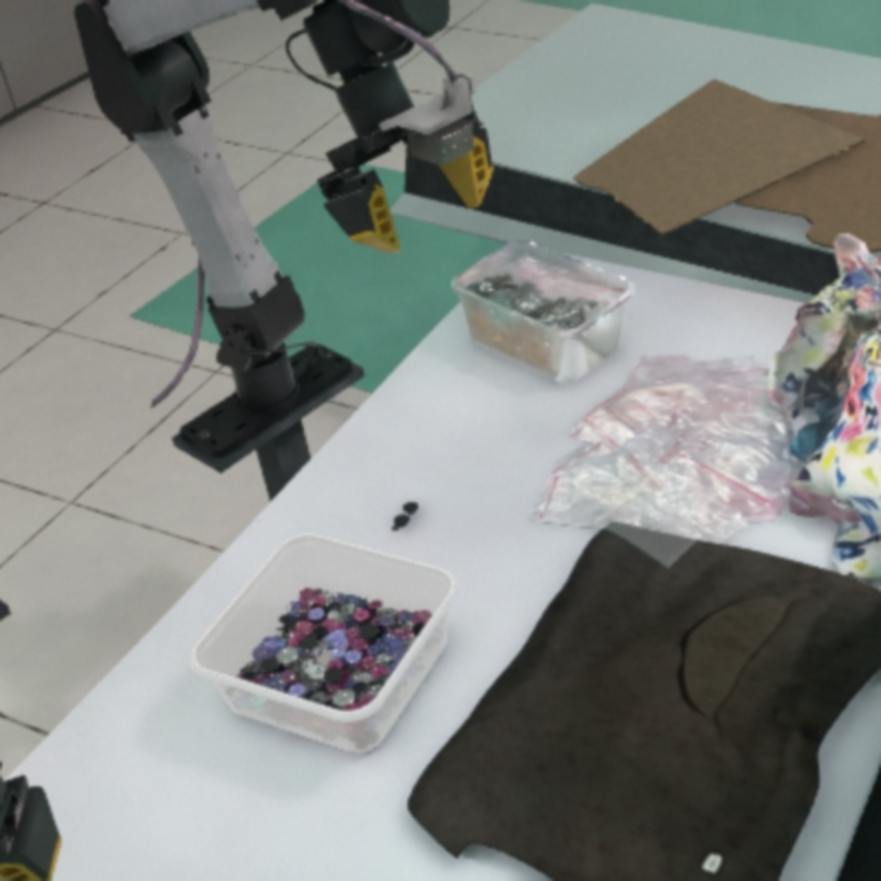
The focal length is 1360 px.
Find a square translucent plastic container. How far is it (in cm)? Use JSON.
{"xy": [426, 584], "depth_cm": 121.3}
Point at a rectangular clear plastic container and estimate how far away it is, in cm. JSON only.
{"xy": [542, 344], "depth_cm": 150.5}
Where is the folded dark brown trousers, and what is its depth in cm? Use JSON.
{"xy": [580, 752], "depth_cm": 109.9}
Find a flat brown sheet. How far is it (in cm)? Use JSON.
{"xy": [727, 135], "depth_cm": 169.0}
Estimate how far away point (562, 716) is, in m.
1.128
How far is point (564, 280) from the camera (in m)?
1.565
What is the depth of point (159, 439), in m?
2.009
